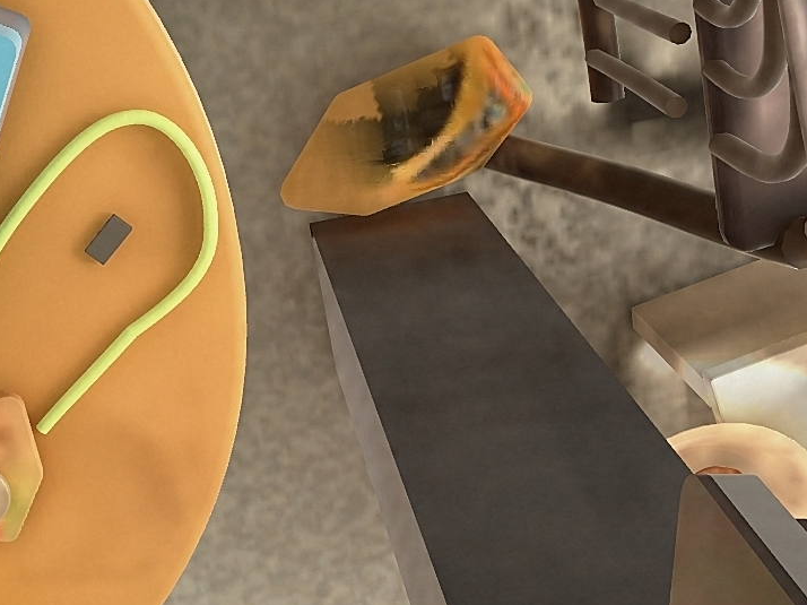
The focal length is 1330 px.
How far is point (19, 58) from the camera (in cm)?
29.8
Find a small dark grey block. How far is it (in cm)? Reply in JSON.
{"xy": [98, 250], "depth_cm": 32.8}
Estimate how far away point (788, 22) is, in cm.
53.2
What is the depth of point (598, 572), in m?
0.60
